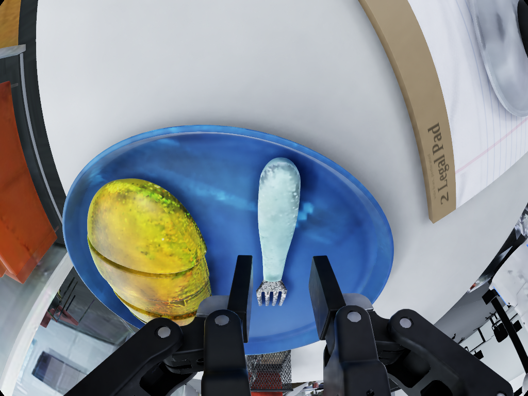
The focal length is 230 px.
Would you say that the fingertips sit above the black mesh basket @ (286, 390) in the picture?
yes
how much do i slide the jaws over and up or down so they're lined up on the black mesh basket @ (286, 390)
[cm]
2 to the right / 22 down
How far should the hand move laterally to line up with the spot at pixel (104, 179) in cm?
10 to the left
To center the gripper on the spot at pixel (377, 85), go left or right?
right
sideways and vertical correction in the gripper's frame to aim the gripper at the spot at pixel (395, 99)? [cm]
6 to the right / 9 up
